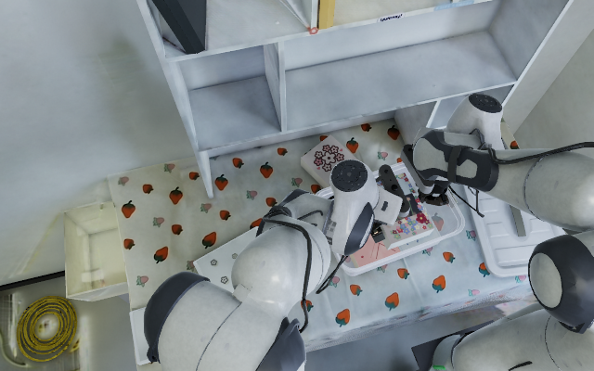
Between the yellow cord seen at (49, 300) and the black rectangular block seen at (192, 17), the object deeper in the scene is the yellow cord.
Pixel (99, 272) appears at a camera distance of 160.1 centimeters.
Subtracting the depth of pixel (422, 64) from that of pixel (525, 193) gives -51.2 centimeters.
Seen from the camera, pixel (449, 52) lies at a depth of 124.2 centimeters.
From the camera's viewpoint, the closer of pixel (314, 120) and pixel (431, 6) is pixel (431, 6).
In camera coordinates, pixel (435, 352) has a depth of 119.0 centimeters.
